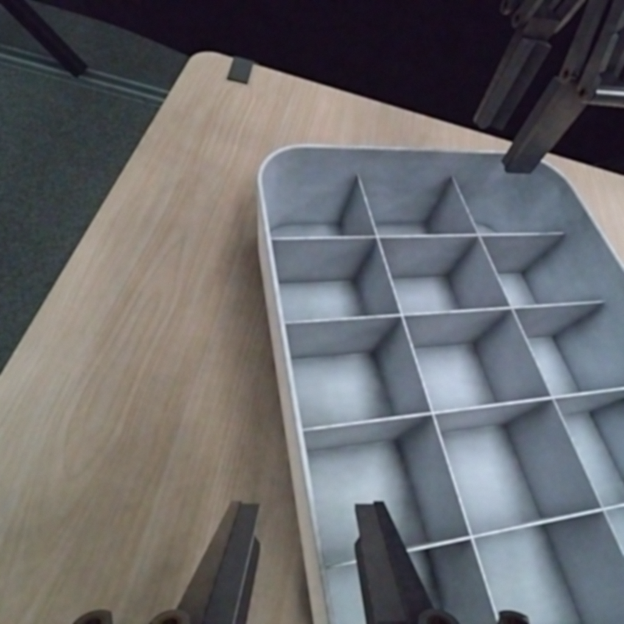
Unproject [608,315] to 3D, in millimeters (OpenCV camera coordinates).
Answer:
(205, 2, 306)

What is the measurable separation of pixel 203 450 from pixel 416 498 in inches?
5.12

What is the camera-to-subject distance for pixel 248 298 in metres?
0.322

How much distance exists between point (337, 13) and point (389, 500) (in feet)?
4.407

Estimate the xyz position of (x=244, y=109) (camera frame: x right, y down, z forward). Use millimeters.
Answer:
(-65, -195, 426)

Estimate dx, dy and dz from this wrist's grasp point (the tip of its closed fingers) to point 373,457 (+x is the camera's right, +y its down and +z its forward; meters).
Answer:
(0.040, 0.005, 0.097)

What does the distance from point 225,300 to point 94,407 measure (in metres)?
0.107

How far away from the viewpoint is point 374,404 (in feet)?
0.959

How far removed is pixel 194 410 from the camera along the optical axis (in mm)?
274

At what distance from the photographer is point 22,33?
1.321 m

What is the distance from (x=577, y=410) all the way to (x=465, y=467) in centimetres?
9.4

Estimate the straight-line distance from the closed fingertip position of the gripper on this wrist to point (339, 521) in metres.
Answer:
0.084

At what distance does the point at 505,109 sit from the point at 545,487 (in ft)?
0.863

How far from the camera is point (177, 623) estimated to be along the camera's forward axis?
0.352 feet

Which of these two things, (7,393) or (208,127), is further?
(208,127)

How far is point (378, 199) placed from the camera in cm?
35.2

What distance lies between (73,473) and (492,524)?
0.801ft

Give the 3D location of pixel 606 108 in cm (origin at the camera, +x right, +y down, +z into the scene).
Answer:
(88.7, -61.5, 133.7)

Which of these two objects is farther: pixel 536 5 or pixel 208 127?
pixel 208 127

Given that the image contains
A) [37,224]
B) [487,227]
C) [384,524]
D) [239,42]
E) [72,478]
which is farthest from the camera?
[239,42]

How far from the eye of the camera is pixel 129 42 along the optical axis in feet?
4.596

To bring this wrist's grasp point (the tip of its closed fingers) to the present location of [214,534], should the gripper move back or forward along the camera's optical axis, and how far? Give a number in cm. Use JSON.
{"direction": "back", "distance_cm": 2.5}

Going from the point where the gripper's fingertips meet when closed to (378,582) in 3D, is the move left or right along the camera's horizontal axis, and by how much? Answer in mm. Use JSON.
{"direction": "right", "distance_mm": 21}

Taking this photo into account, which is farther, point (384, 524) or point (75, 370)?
point (75, 370)

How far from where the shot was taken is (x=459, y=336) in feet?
1.032

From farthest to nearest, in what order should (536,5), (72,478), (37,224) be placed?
(37,224) → (536,5) → (72,478)

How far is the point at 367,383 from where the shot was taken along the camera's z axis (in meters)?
0.299
